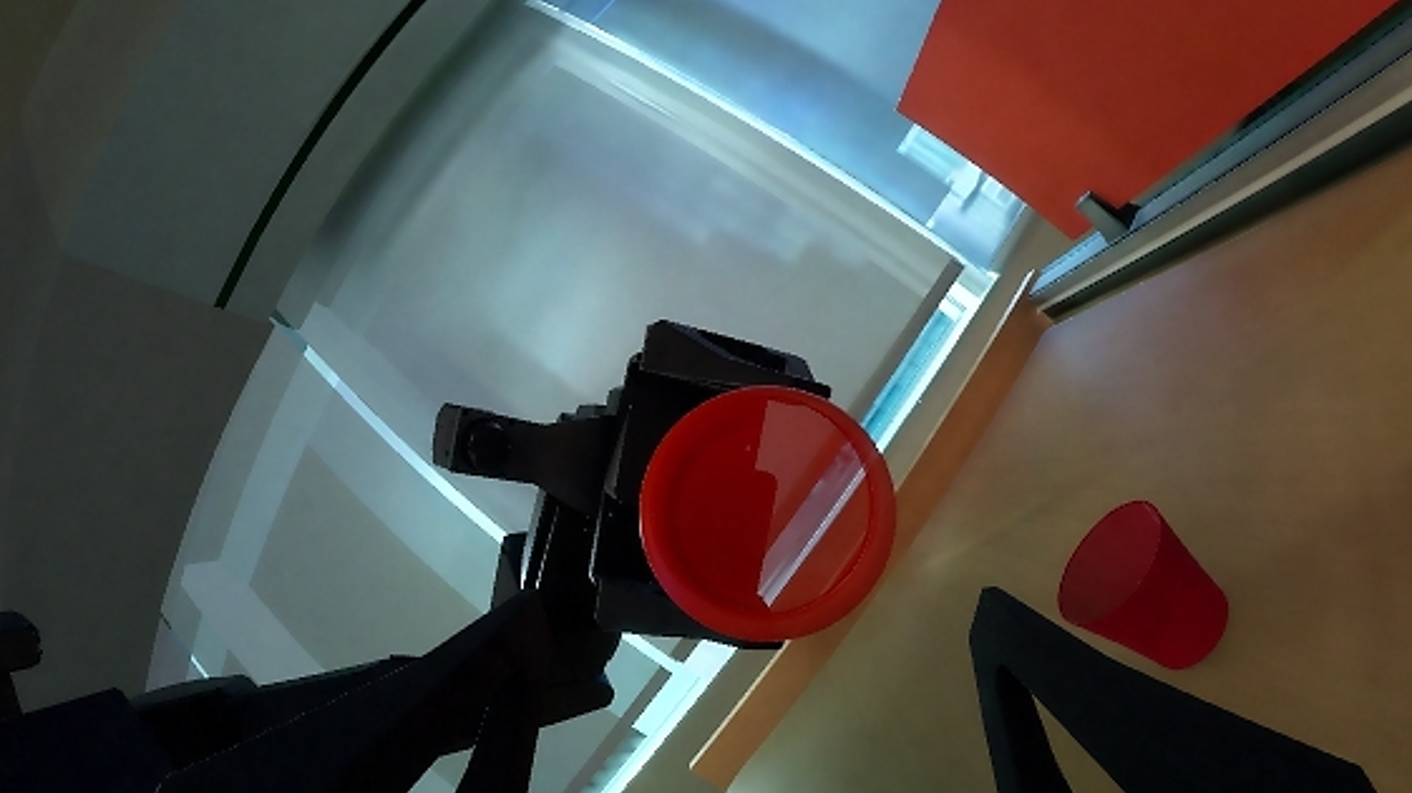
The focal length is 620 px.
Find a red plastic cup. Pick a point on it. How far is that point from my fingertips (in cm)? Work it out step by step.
Where the fingertips would meet: pixel (760, 621), depth ≈ 10.8 cm
Red plastic cup: pixel (751, 552), depth ≈ 12.6 cm
Ahead = object depth − fingertip depth = 12.6 − 10.8 = 1.8 cm
Right of the fingertips ≈ -0.2 cm
Down from the fingertips ≈ -0.8 cm
Straight-line distance = √(ahead² + right² + down²) = √(1.8² + (-0.2)² + (-0.8)²) = 2.0 cm
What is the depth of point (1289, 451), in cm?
28.5
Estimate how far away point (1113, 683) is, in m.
0.065
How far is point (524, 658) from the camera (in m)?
0.094
